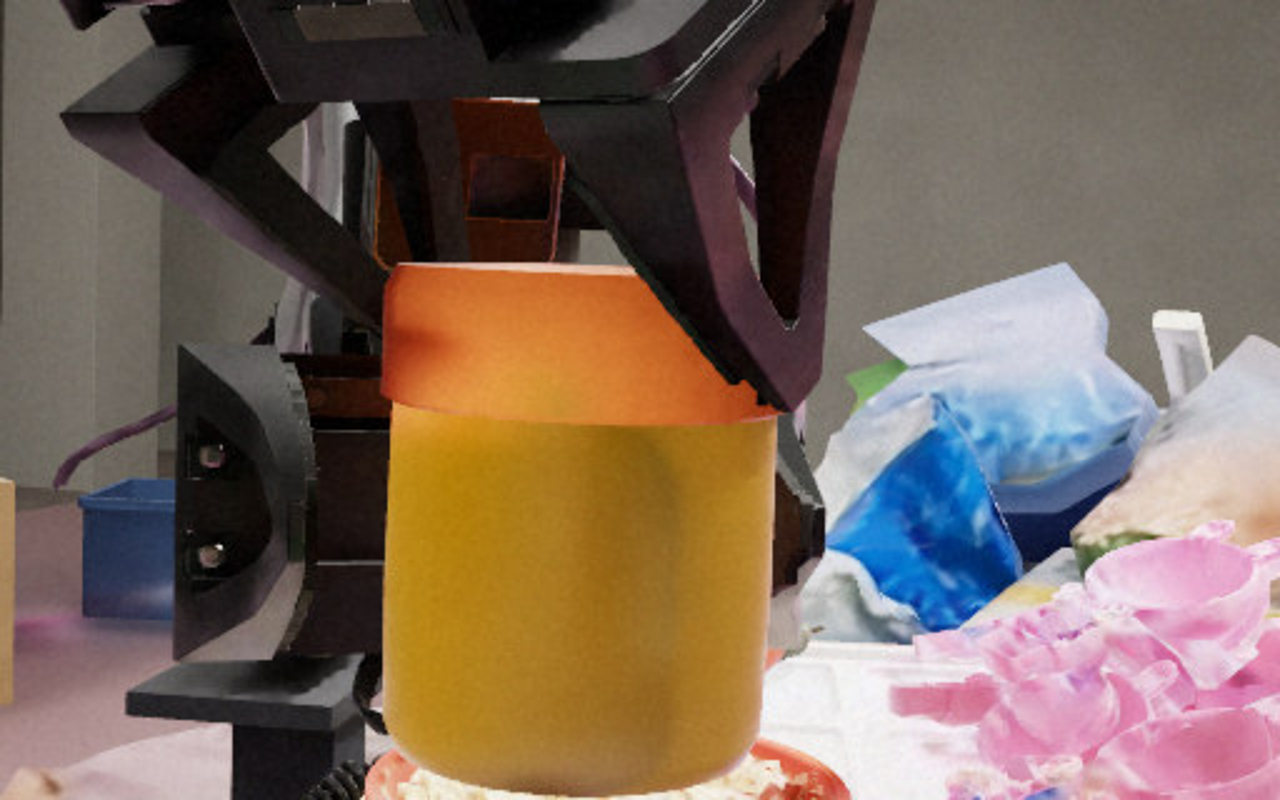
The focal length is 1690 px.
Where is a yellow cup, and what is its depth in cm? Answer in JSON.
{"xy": [546, 608], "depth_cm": 26.3}
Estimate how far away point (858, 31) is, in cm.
25.2
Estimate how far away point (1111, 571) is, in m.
0.579
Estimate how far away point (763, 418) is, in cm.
27.6
